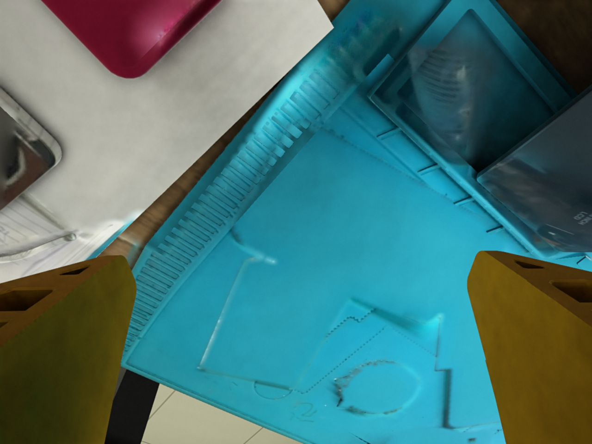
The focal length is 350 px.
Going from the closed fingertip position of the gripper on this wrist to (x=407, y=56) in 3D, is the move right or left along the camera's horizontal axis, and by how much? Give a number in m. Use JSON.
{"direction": "right", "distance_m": 0.047}

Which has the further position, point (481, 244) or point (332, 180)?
point (481, 244)

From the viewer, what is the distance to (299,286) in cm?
21.9

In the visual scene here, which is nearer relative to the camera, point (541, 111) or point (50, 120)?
point (50, 120)

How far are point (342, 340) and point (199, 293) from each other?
0.339 feet

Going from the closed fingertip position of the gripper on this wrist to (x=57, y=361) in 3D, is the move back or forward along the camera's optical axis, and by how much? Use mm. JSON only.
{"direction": "back", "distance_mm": 31}

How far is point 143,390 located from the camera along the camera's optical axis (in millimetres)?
397

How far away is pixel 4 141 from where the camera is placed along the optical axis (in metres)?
0.143

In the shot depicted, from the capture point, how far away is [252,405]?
0.891ft

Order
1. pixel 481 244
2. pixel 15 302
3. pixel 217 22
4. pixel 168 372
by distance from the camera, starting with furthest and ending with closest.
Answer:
pixel 168 372, pixel 481 244, pixel 217 22, pixel 15 302

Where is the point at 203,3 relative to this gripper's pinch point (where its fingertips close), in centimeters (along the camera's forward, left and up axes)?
(1.1, 3.0, 8.0)

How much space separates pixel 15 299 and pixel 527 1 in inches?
8.43

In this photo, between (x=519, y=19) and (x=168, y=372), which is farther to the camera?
(x=168, y=372)

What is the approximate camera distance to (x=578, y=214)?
16.8 cm

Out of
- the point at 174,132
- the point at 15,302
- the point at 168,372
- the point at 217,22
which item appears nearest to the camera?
the point at 15,302

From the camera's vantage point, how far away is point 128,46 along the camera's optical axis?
11.4cm

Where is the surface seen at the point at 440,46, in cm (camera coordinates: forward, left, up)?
(15.7, -6.4, 7.8)

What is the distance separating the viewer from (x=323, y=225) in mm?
199

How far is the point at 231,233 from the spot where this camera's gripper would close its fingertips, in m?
0.107

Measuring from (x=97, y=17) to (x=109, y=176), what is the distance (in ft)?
0.233

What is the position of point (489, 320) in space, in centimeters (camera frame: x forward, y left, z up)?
(9.0, -5.0, -2.5)

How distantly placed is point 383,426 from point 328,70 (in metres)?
0.283

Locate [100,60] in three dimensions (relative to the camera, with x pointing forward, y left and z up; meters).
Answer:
(0.116, 0.065, 0.053)

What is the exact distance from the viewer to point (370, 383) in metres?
0.268

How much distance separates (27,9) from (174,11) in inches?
2.55

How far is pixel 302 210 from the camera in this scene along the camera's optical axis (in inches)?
7.64

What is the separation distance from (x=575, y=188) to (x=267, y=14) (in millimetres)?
149
